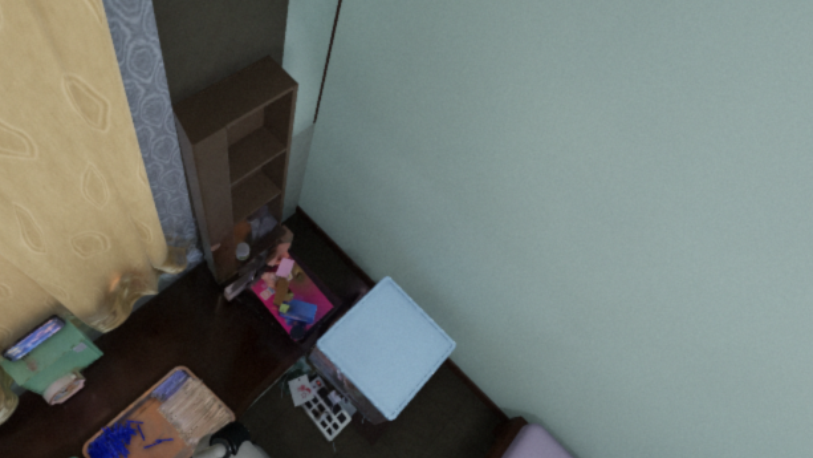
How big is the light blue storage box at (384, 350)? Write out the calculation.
Physical span ≈ 49.0 cm
Edge pixels: (341, 394), (424, 311)
Apparent span = sqrt((424 - 341)^2 + (394 - 311)^2) = 117 px
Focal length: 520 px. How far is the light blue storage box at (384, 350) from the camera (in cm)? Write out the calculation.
Distance from the camera = focal length * physical span / apparent span = 520 * 49.0 / 117 = 217.8 cm
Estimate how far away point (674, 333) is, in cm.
145.7
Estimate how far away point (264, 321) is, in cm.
207.2
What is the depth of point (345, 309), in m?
2.21
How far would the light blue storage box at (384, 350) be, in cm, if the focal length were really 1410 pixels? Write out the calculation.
Distance from the camera = focal length * physical span / apparent span = 1410 * 49.0 / 117 = 590.5 cm
